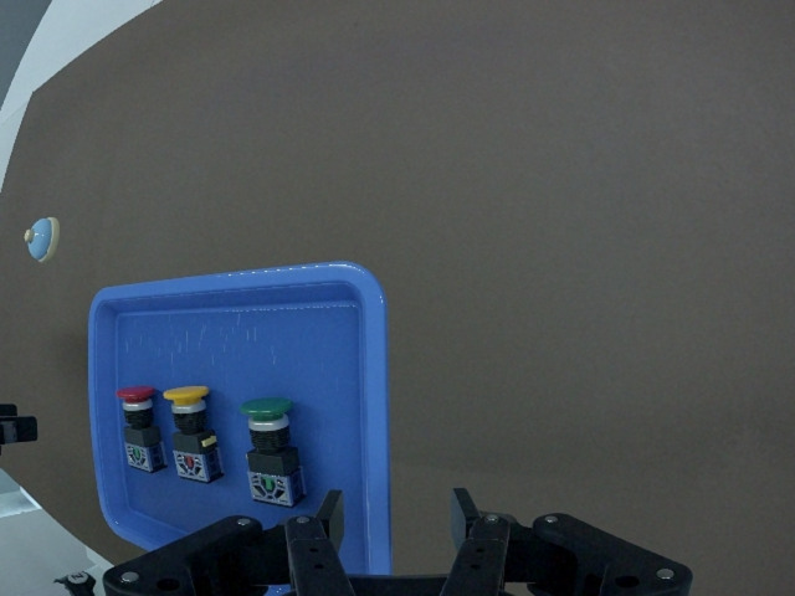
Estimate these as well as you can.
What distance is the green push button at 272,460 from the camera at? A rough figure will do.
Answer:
26 centimeters
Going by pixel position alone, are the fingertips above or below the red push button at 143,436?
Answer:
below
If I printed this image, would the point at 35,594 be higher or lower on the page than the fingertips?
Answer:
lower
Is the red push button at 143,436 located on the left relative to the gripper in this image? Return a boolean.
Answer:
true
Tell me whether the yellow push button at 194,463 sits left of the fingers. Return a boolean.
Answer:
true
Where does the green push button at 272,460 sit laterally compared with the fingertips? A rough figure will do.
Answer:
left by 9 centimeters
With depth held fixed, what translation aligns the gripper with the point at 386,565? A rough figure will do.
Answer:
left by 1 centimeter / down by 8 centimeters
